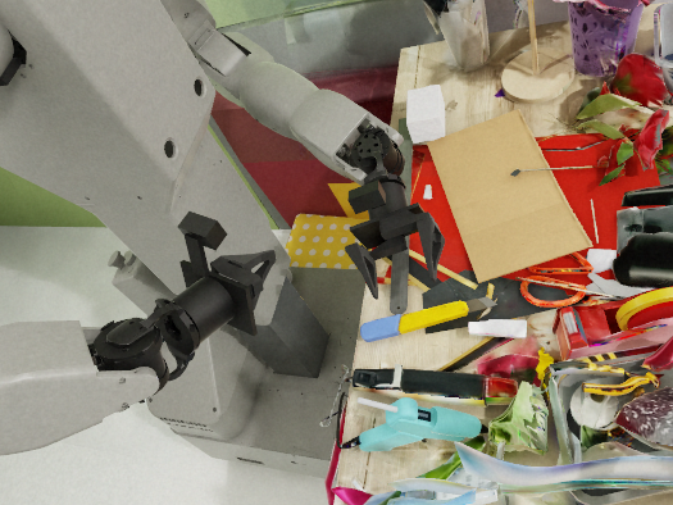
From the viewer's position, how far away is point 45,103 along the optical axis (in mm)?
847

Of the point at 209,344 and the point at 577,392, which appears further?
the point at 209,344

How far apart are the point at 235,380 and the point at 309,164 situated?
60.8 centimetres

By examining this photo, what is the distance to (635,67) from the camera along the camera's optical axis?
41.01 inches

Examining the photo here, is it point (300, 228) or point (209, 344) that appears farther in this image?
point (300, 228)

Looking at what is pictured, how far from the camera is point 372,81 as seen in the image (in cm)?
150.1

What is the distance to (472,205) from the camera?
42.11 inches

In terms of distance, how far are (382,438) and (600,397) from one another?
0.271m

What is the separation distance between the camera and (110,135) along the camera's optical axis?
0.872m

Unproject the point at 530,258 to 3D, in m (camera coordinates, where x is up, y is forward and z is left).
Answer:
(-0.009, 0.965, -0.281)

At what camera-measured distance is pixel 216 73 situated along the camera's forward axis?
119.3 cm

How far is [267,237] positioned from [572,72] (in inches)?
24.64

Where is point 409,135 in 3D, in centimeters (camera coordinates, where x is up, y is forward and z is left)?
(21.2, 120.6, -13.2)

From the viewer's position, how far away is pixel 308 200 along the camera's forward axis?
1.935 m

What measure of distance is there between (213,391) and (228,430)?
112 mm

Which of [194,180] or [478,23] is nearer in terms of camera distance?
[194,180]

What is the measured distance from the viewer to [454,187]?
1.102 meters
